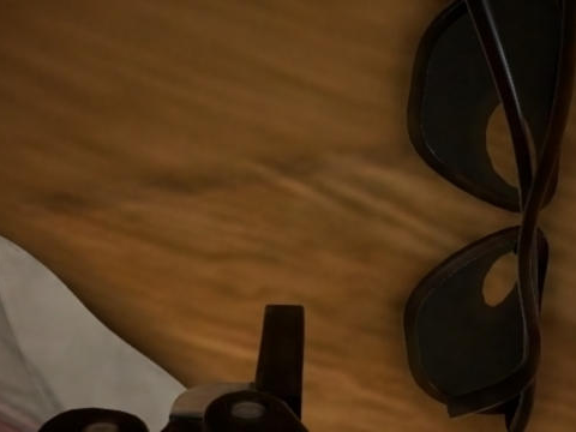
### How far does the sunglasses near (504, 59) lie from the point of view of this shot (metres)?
Approx. 0.195 m

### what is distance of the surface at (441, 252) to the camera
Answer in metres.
Approx. 0.242 m

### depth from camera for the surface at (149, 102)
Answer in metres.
Approx. 0.222 m

